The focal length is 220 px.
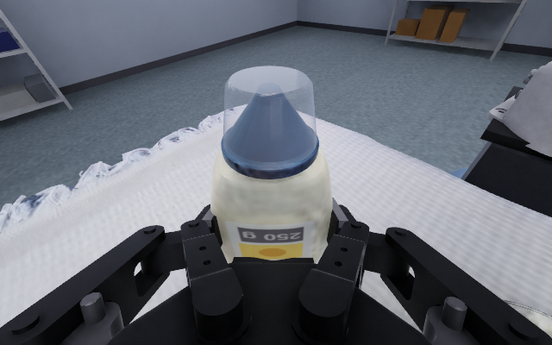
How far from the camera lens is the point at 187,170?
12.47 inches

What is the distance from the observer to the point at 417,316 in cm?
8.3

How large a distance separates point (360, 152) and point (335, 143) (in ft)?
0.133

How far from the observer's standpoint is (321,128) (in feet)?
1.239

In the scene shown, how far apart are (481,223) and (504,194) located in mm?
182

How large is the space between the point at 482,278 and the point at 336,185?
154 millimetres

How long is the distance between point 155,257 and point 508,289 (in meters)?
0.268

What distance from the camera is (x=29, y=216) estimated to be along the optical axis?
0.270 m

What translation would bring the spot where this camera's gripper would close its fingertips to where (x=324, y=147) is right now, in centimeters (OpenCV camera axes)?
(7.4, -6.4, 18.5)

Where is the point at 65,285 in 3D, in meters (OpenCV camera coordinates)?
(-0.066, 0.035, 0.070)

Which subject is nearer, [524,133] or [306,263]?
[306,263]

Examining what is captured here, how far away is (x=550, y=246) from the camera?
20.9cm

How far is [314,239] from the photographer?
12.7cm

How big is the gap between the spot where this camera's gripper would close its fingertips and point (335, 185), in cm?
14.9

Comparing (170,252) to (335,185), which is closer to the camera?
(170,252)

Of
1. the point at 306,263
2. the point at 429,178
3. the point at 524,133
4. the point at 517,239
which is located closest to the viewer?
the point at 306,263

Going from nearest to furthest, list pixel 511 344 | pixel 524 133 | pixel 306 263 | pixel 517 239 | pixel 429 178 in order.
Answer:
pixel 511 344 < pixel 306 263 < pixel 517 239 < pixel 429 178 < pixel 524 133

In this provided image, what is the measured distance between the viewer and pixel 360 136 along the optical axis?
1.159 ft

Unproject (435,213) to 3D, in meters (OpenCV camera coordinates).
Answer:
(0.173, 0.045, 0.242)

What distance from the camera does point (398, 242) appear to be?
0.307 ft

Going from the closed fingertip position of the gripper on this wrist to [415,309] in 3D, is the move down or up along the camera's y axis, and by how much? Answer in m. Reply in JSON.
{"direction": "down", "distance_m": 0.025}

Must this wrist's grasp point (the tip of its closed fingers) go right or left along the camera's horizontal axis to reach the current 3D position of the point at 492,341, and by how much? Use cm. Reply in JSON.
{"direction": "right", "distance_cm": 5.5}

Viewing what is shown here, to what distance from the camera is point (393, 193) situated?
10.46 inches

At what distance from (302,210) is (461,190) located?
0.850 feet

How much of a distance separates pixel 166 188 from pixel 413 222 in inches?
11.66

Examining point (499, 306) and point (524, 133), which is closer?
point (499, 306)

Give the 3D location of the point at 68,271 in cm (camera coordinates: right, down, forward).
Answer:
(-20.3, 9.7, 21.8)
